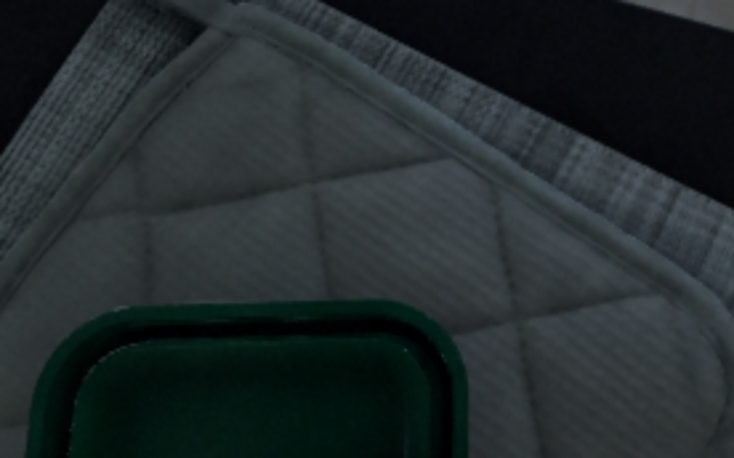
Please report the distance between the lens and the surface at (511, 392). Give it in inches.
7.0 in, roughly.
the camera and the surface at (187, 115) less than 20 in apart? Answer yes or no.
yes
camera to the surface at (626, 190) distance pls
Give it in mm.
The surface at (626, 190) sits about 190 mm away.
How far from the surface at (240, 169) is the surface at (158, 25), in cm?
About 6.3 cm apart.
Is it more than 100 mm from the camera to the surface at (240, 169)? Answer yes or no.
yes
